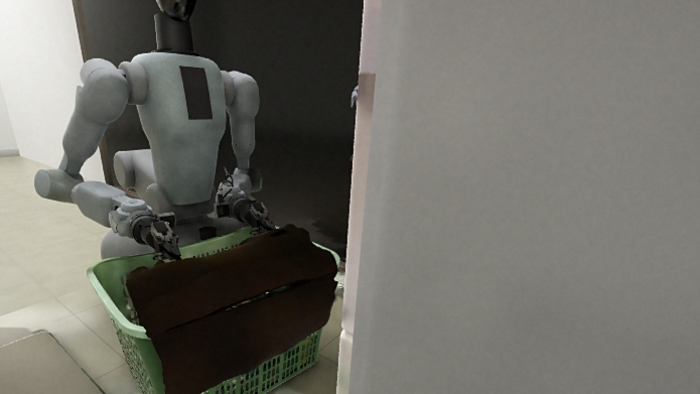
1. What does the dark brown garment measure across?
about 0.256 meters
2. How much length does the dark brown garment have?
about 0.437 meters
